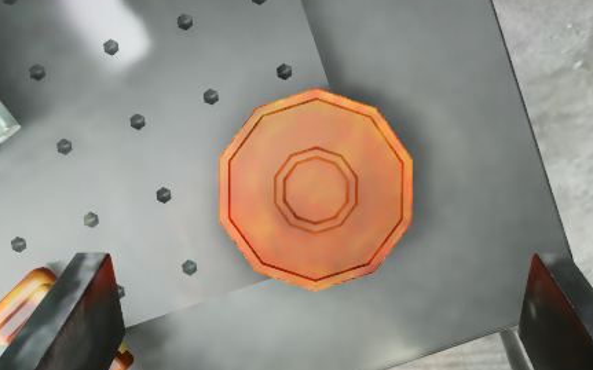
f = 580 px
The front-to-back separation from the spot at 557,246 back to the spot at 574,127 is 729 mm.
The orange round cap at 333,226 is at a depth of 182 mm.
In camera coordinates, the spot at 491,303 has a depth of 202 mm.
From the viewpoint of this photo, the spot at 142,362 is 206 mm away.
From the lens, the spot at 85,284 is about 107 mm away.
